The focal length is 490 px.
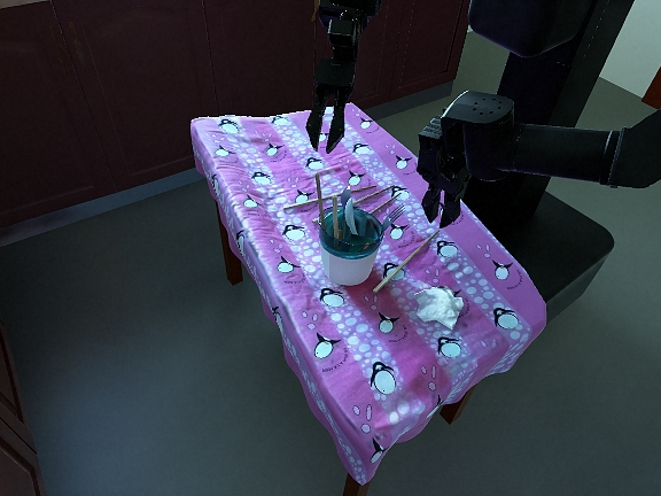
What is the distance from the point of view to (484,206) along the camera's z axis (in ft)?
4.568

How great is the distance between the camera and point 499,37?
0.937 metres

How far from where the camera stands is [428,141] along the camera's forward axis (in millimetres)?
856

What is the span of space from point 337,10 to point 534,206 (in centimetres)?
79.5

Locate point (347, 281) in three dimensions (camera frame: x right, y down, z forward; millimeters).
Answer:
(33, 66, 972)

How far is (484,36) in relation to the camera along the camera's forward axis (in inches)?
38.28

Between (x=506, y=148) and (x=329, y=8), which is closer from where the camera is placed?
(x=506, y=148)

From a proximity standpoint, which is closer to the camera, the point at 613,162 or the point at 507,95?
the point at 613,162

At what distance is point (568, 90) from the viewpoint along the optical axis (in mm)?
1106

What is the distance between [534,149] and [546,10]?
11.27 inches

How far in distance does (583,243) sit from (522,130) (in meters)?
0.800

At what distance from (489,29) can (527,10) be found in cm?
9.0

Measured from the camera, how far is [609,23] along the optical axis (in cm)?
103.6

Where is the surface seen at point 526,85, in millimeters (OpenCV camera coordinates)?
(446, -370, 1134)

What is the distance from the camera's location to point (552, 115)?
113.3 centimetres

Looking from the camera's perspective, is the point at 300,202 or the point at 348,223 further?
the point at 300,202

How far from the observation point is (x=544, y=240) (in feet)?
4.664
